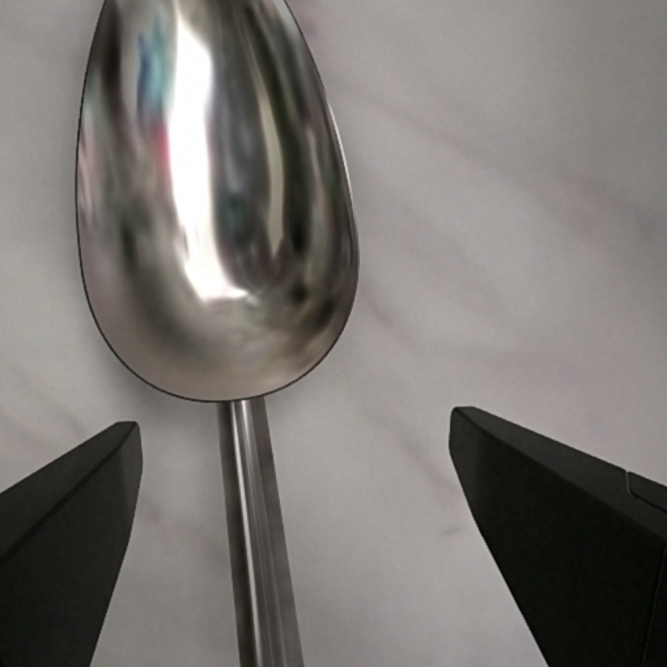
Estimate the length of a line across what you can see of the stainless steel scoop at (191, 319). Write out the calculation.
True size ≈ 8.9 cm
Edge pixels: (98, 328), (353, 304)
Size in the image = √((353 − 98)² + (328 − 304)²) = 256 px
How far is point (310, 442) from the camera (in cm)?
24.8
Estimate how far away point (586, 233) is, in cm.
26.8
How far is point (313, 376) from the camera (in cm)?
24.8
